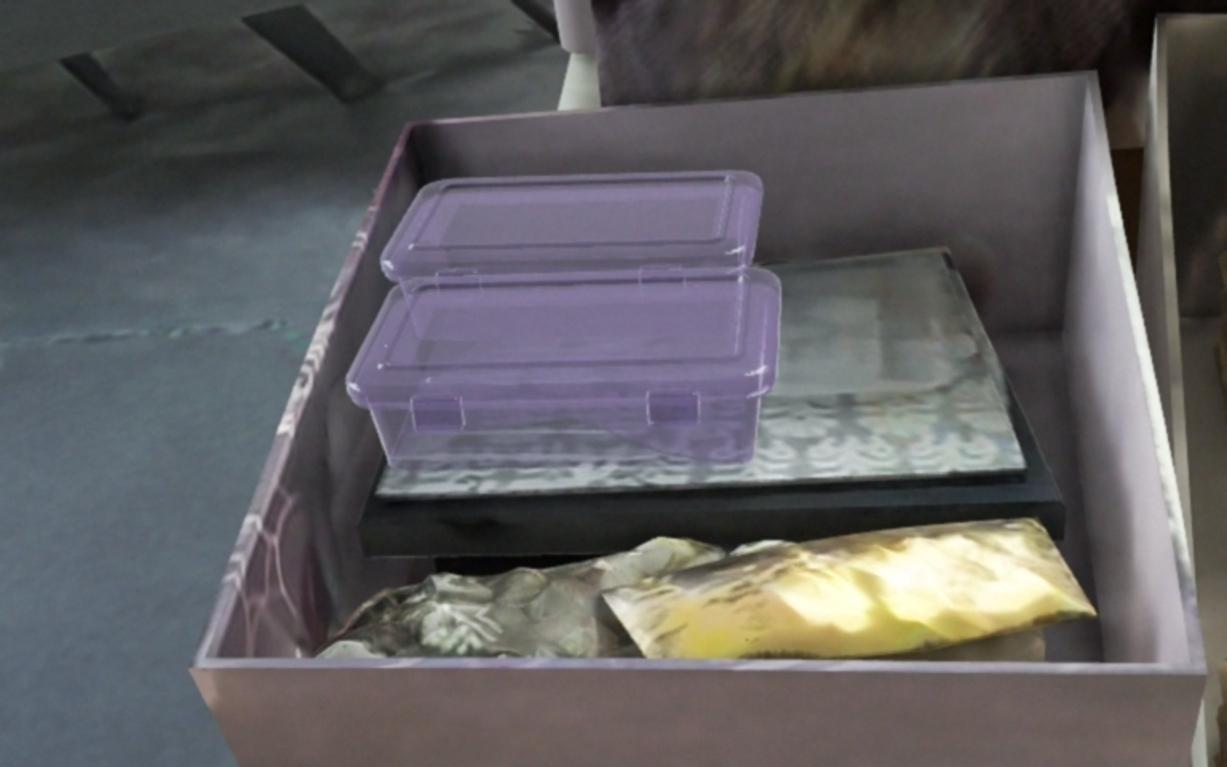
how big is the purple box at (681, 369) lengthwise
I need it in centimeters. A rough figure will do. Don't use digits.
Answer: Eleven centimetres.
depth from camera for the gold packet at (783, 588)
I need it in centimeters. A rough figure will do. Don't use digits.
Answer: Thirty-nine centimetres.
